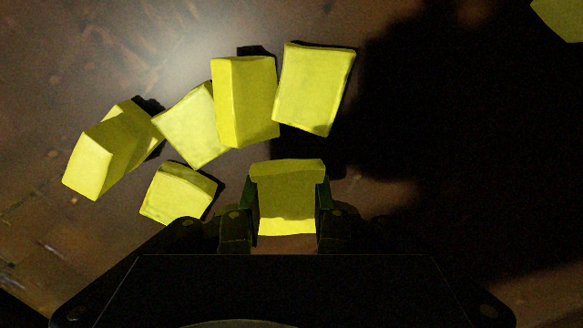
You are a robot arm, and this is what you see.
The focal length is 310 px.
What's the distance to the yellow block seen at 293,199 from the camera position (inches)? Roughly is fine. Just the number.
7
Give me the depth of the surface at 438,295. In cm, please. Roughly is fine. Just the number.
4
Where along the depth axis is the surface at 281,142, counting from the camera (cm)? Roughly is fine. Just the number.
22
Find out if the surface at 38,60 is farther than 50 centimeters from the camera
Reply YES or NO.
NO
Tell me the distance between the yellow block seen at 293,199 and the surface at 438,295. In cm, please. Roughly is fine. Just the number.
13
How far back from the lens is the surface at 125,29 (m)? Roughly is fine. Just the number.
0.19
